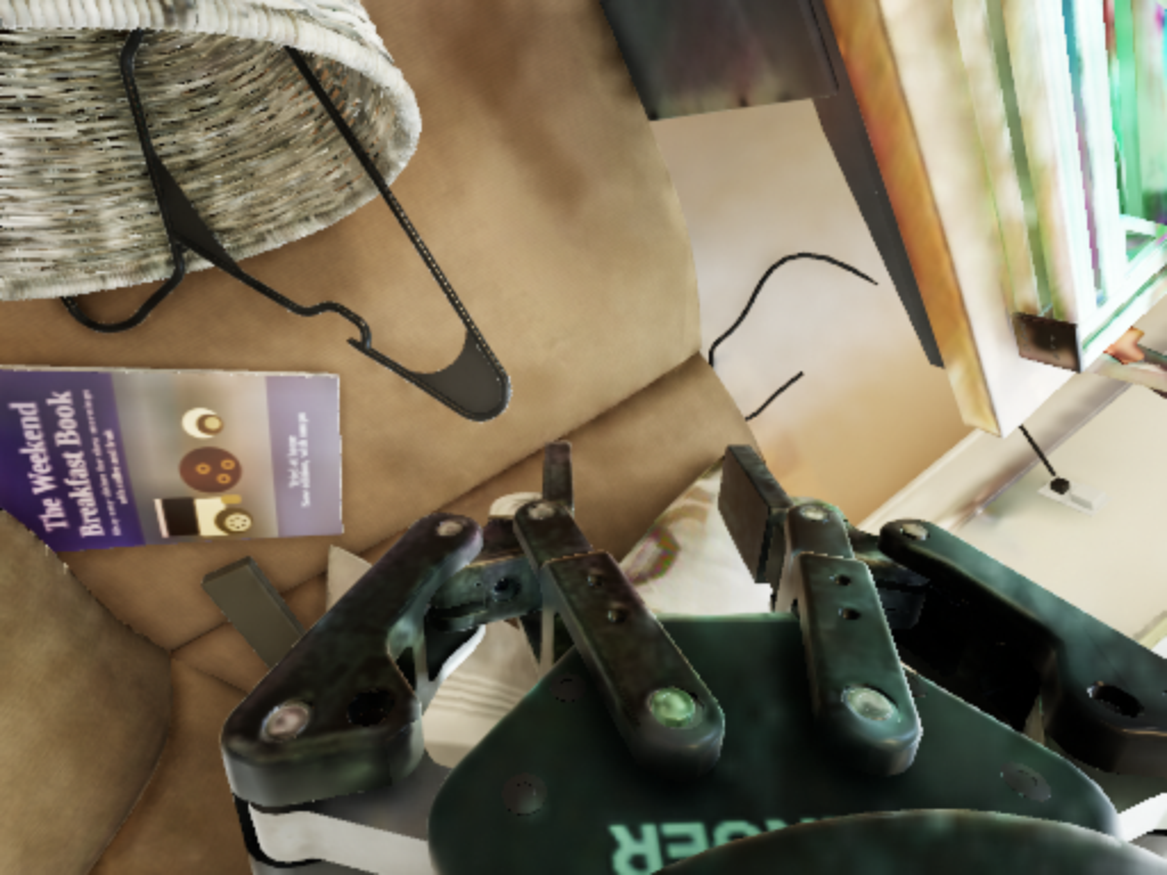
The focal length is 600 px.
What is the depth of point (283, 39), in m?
0.197
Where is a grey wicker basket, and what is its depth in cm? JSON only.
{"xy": [304, 165], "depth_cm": 38.6}
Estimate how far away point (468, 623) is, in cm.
12.1
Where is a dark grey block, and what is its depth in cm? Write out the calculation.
Position in the image: (254, 611)
Endpoints: (232, 626), (276, 590)
Size in the image = √((276 - 232)² + (626 - 590)²) = 57 px
True size ≈ 4.8 cm
Depth = focal length · true size / size in the image = 600 · 4.8 / 57 = 50.5 cm
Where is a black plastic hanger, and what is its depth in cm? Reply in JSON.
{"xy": [479, 370], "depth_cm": 38.9}
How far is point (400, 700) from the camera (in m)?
0.078
